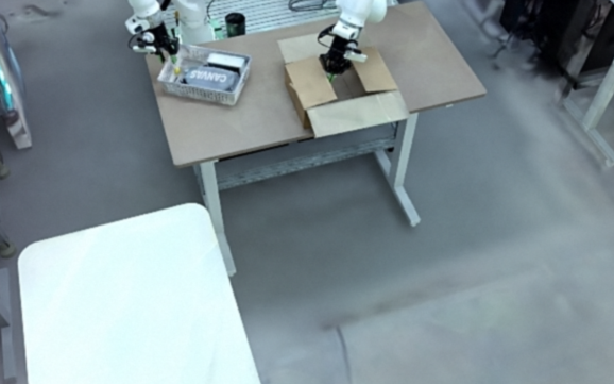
From the look of it, the white basket at pixel column 170, row 83 is 2.31 m from the camera.
From the look of it, pixel column 299, row 224 is 3.11 m from the camera.
From the look of it, pixel column 350, row 43 is 2.18 m from the camera.
From the look of it, pixel column 514, row 224 is 3.13 m from the camera.
From the look of it, pixel column 117, row 56 is 3.84 m from the camera.
From the look of it, pixel column 272, row 193 is 3.23 m from the camera.
